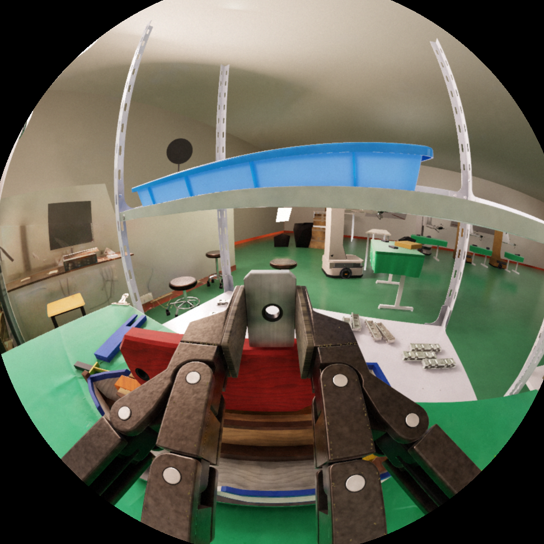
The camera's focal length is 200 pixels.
1. Tell me if pixel (226, 204) is farther away than pixel (465, 148). True or false?
false
2. depth from camera for the blue slotted plank seen at (103, 354)
Answer in a sentence.
From where the picture was taken, the blue slotted plank seen at (103, 354) is about 274mm away.
3. Along the viewing direction, how far away is pixel (166, 212)? Answer in a sentence.
From the lens, pixel (166, 212) is about 320mm away.
4. Depth order question: does pixel (294, 382) come after pixel (415, 338) going away from the camera? True or false?
false
